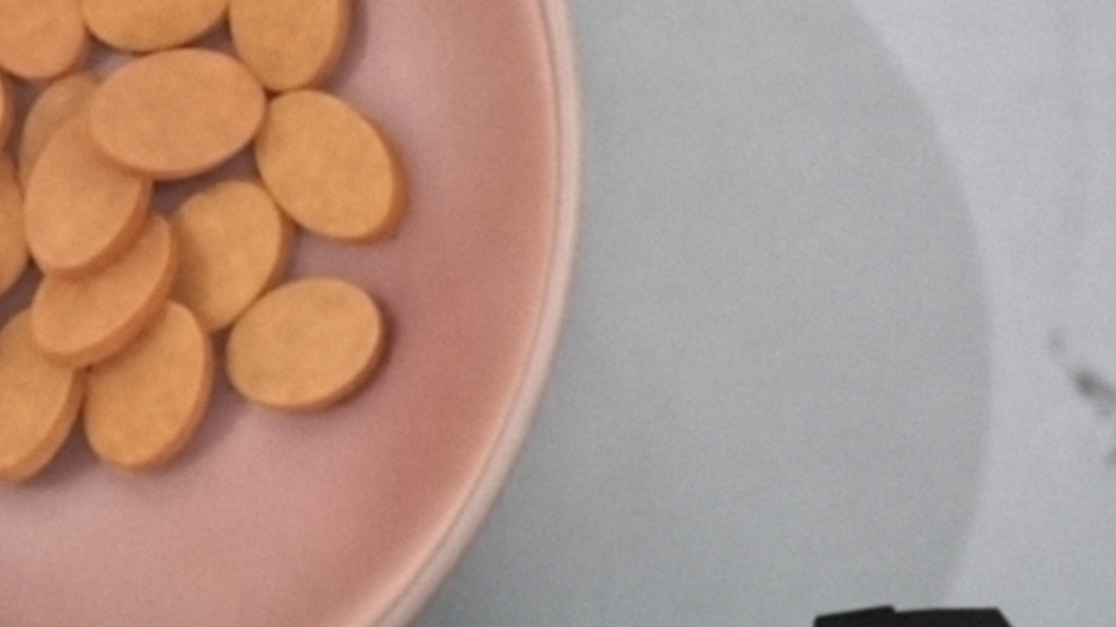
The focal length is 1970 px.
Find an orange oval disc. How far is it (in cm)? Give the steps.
Position in the image: (134, 114)
Edges: (82, 136), (264, 91)
Apparent span = sqrt((264 - 82)**2 + (136 - 91)**2) = 187 px
Physical span ~ 2.3 cm
Distance from the camera = focal length * physical span / apparent span = 1970 * 2.3 / 187 = 24.2 cm
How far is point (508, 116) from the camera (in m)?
0.220
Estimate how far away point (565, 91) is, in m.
0.182
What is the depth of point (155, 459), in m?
0.241
